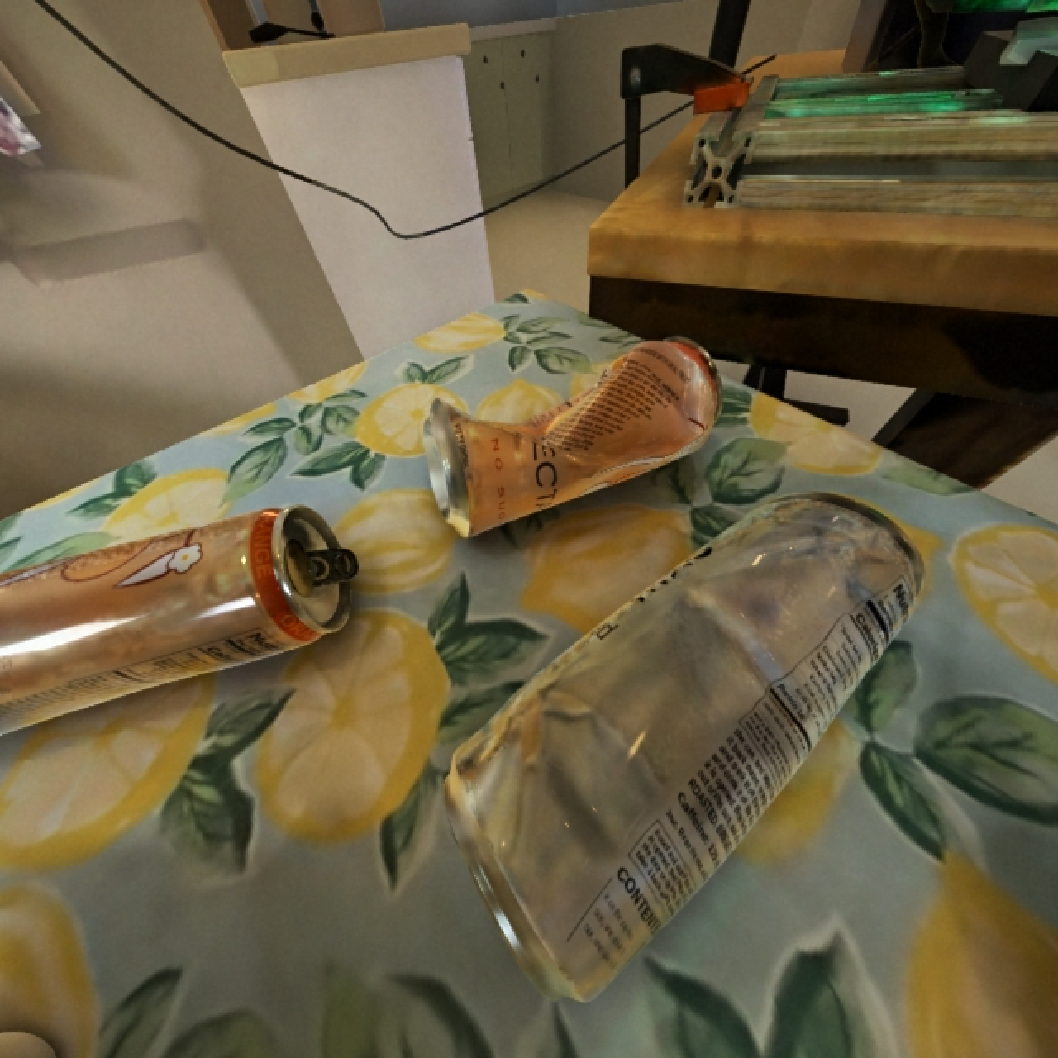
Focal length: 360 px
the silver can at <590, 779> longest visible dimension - 15 cm.
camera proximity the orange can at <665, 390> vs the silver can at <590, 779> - The silver can.
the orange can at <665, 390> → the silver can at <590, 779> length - 16 cm.
